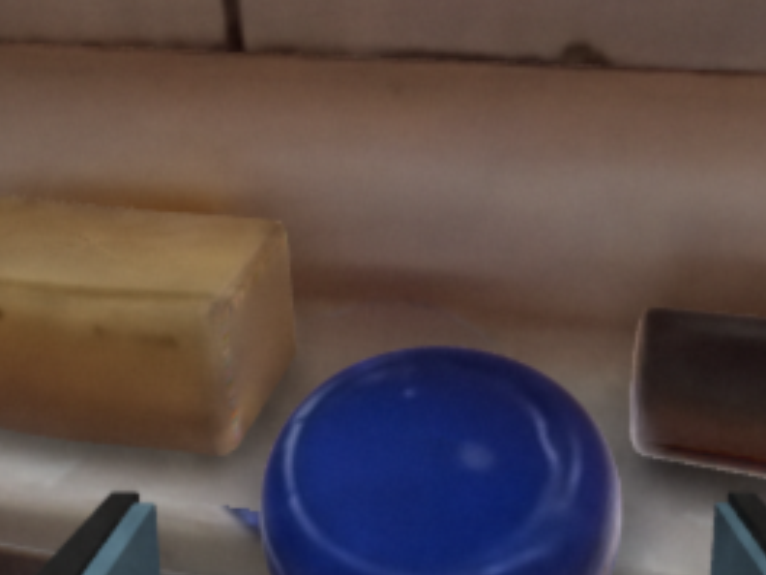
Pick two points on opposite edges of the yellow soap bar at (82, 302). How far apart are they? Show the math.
Real size ≈ 6.3 cm
Edge pixels: (70, 440), (92, 203)
Size in pixels = √((92 - 70)² + (440 - 203)²) = 238 px
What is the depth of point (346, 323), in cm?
22.3
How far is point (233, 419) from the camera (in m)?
0.169
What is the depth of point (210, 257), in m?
0.172
